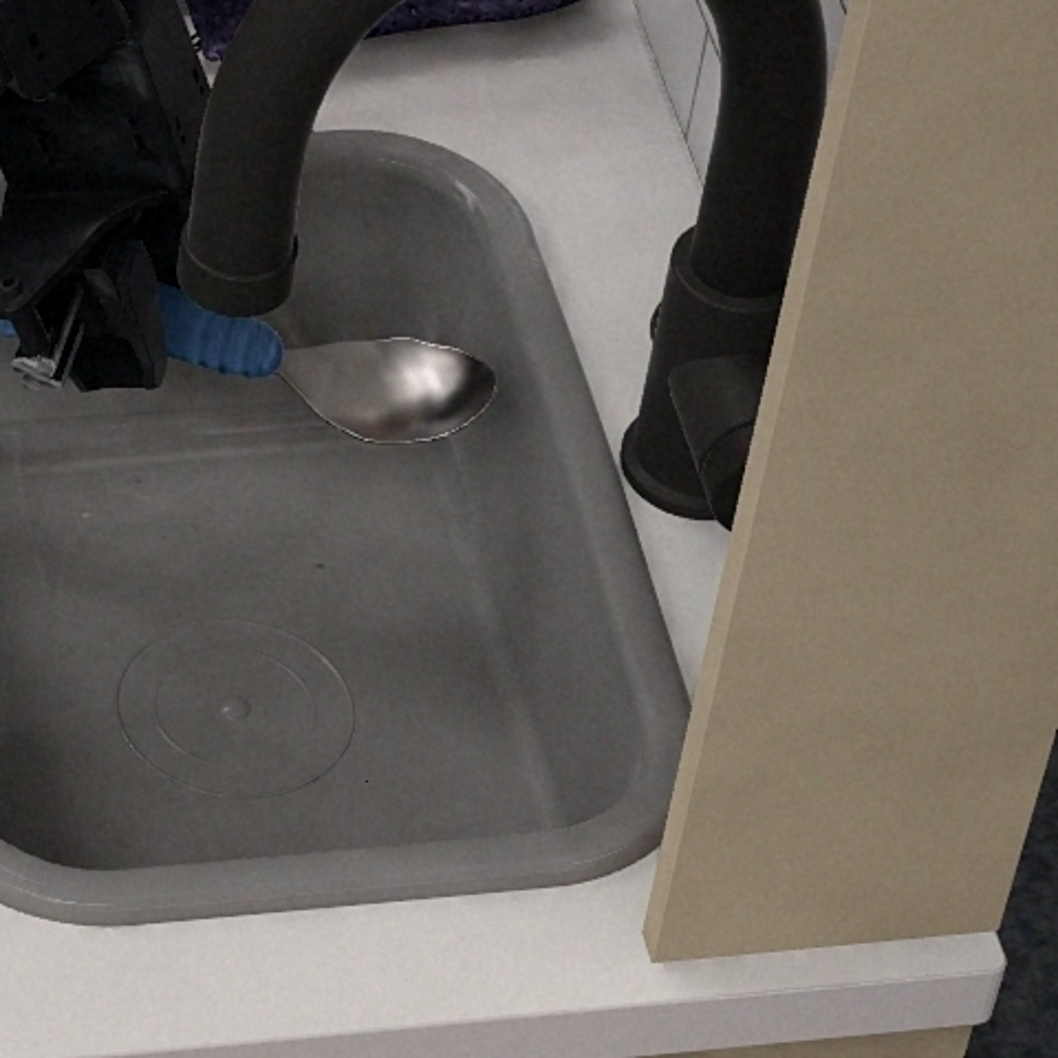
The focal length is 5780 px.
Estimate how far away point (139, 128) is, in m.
1.308
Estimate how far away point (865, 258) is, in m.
1.112
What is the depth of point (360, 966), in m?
1.250
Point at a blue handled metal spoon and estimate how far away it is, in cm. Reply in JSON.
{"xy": [360, 404], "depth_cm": 137.7}
